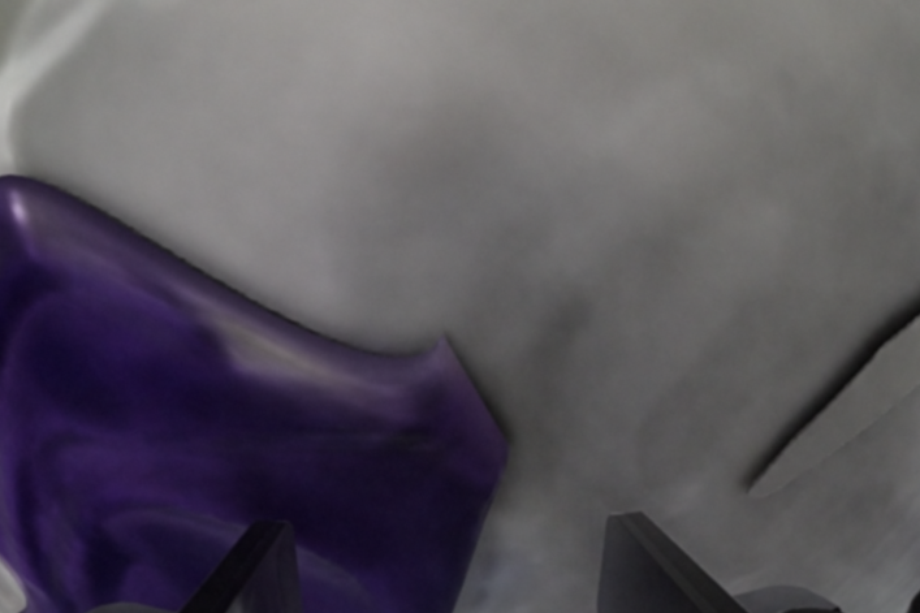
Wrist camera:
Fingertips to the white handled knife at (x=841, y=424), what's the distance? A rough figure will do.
9 centimetres
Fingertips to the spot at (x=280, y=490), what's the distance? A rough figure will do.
3 centimetres
